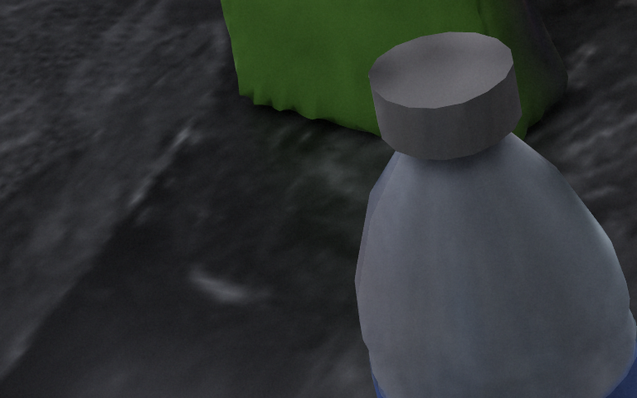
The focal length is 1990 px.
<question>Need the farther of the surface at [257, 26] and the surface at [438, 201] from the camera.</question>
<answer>surface at [257, 26]</answer>
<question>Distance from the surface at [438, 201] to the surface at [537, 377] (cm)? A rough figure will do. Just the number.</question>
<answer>5</answer>
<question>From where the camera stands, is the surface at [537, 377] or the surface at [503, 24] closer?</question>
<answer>surface at [537, 377]</answer>
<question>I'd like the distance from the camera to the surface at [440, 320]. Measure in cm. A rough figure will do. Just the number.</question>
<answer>44</answer>
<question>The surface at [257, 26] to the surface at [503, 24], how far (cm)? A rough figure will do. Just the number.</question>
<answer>12</answer>
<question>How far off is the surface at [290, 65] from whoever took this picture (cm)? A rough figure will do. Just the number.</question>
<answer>82</answer>
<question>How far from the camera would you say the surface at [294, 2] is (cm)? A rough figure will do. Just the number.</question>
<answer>81</answer>
